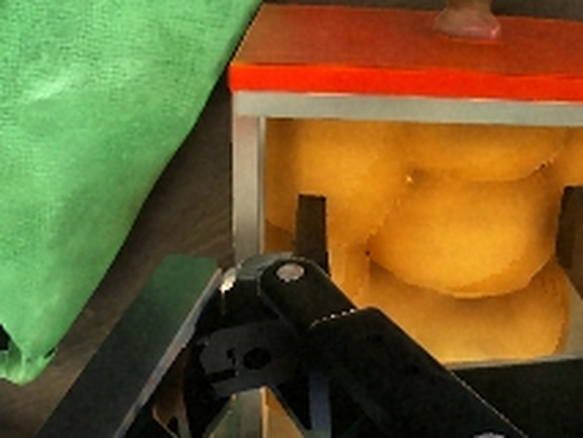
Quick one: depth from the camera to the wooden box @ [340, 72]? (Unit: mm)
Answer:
128
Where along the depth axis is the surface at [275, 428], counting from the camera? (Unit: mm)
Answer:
204
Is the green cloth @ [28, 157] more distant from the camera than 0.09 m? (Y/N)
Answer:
Y.
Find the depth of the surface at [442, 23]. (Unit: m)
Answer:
0.158
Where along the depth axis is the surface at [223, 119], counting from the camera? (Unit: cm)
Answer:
23.4
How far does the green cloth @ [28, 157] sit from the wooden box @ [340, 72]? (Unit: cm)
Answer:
13.1
